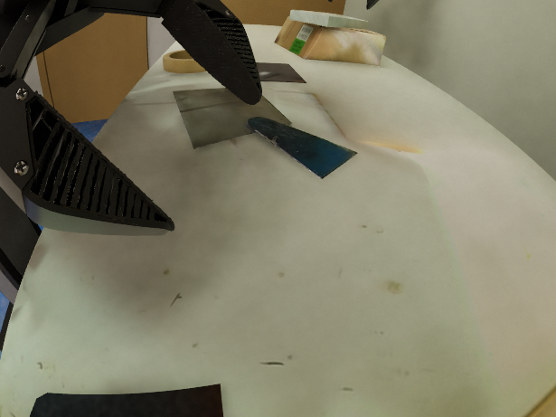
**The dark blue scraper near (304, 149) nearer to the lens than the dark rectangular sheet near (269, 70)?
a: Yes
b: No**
a

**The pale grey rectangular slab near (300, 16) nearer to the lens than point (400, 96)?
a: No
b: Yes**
a

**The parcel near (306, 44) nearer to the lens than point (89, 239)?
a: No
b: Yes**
a

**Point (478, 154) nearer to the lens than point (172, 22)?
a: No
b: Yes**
a

